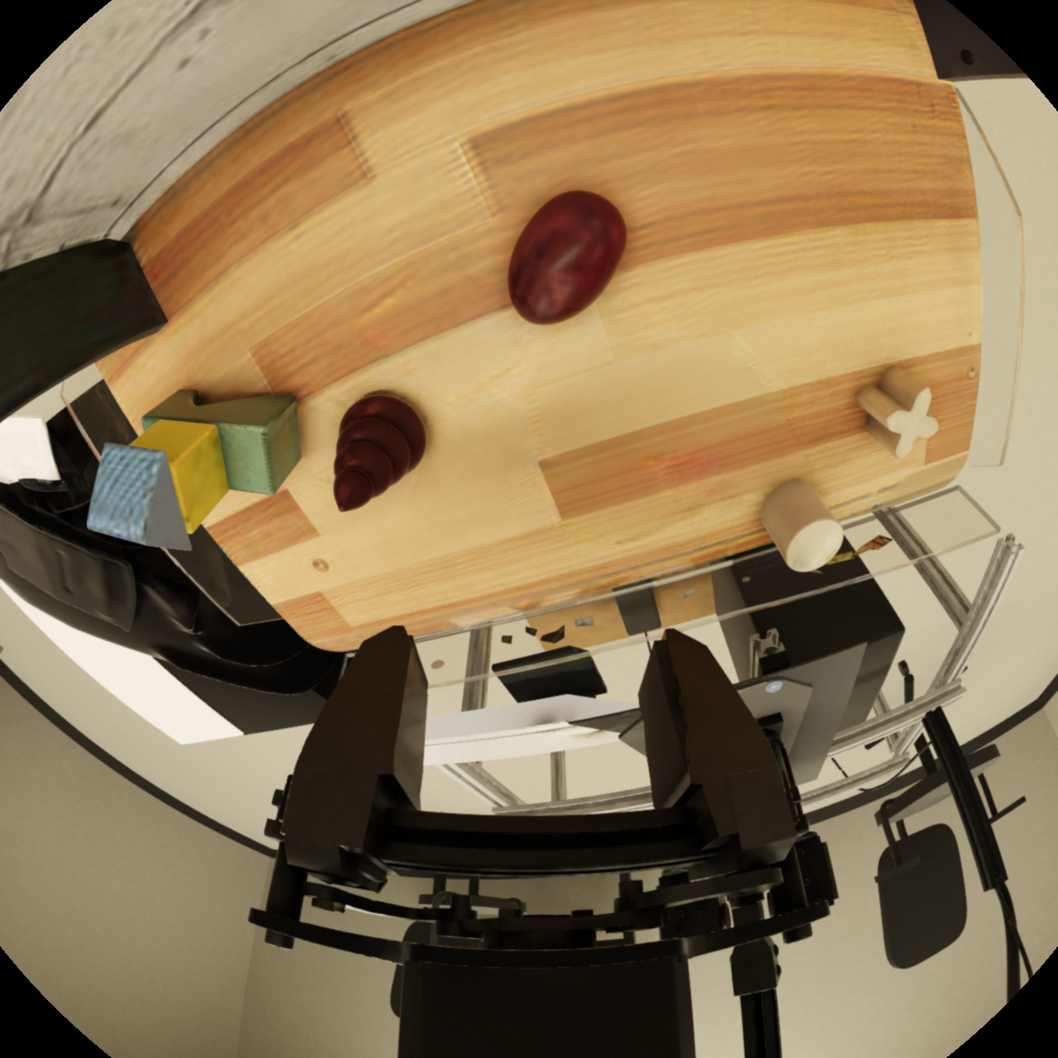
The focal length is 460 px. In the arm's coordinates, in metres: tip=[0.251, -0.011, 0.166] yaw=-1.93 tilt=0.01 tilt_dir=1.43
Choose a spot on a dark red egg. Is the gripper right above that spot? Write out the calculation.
Dark red egg: pixel (567, 279)
Going straight down, the gripper lands at: (534, 457)
Error right in the image ≈ 0.009 m
Error up in the image ≈ 0.070 m
Image right, in the arm's axes = (cos(yaw), sin(yaw)) = (cos(-1.93), sin(-1.93)) = (-0.352, -0.936)
Image up, in the arm's axes = (-sin(yaw), cos(yaw)) = (0.936, -0.352)
Move = error right * image right + error up * image up = 0.009 * (-0.352, -0.936) + 0.070 * (0.936, -0.352) = (0.062, -0.033) m
Goal = tip + move = (0.251, -0.011) + (0.062, -0.033) = (0.313, -0.044) m
Distance to move = sqrt(0.062^2 + (-0.033)^2) = 0.070 m
Lined up (within 0.02 m)? 0.070 >= 0.02, so no
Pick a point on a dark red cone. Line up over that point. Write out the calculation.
Dark red cone: pixel (369, 456)
Going straight down, the gripper lands at: (534, 457)
Error right in the image ≈ -0.052 m
Error up in the image ≈ 0.020 m
Image right, in the arm's axes = (cos(yaw), sin(yaw)) = (cos(-1.93), sin(-1.93)) = (-0.352, -0.936)
Image up, in the arm's axes = (-sin(yaw), cos(yaw)) = (0.936, -0.352)
Move = error right * image right + error up * image up = -0.052 * (-0.352, -0.936) + 0.020 * (0.936, -0.352) = (0.037, 0.042) m
Goal = tip + move = (0.251, -0.011) + (0.037, 0.042) = (0.288, 0.031) m
Distance to move = sqrt(0.037^2 + 0.042^2) = 0.056 m
Already lined up (within 0.02 m)? 0.056 >= 0.02, so no
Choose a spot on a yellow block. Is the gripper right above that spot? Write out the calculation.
Yellow block: pixel (200, 493)
Going straight down, the gripper lands at: (534, 457)
Error right in the image ≈ -0.115 m
Error up in the image ≈ 0.016 m (as if seen from straight overhead; perspective puts the point's pixel below the landing spot)
Image right, in the arm's axes = (cos(yaw), sin(yaw)) = (cos(-1.93), sin(-1.93)) = (-0.352, -0.936)
Image up, in the arm's axes = (-sin(yaw), cos(yaw)) = (0.936, -0.352)
Move = error right * image right + error up * image up = -0.115 * (-0.352, -0.936) + 0.016 * (0.936, -0.352) = (0.055, 0.102) m
Goal = tip + move = (0.251, -0.011) + (0.055, 0.102) = (0.306, 0.091) m
Distance to move = sqrt(0.055^2 + 0.102^2) = 0.116 m
Lined up (within 0.02 m)? 0.116 >= 0.02, so no
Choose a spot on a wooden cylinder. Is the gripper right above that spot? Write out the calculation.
Wooden cylinder: pixel (798, 542)
Going straight down, the gripper lands at: (534, 457)
Error right in the image ≈ 0.105 m
Error up in the image ≈ -0.019 m
Image right, in the arm's axes = (cos(yaw), sin(yaw)) = (cos(-1.93), sin(-1.93)) = (-0.352, -0.936)
Image up, in the arm's axes = (-sin(yaw), cos(yaw)) = (0.936, -0.352)
Move = error right * image right + error up * image up = 0.105 * (-0.352, -0.936) + (-0.019) * (0.936, -0.352) = (-0.055, -0.092) m
Goal = tip + move = (0.251, -0.011) + (-0.055, -0.092) = (0.196, -0.103) m
Distance to move = sqrt((-0.055)^2 + (-0.092)^2) = 0.107 m
Lined up (within 0.02 m)? 0.107 >= 0.02, so no
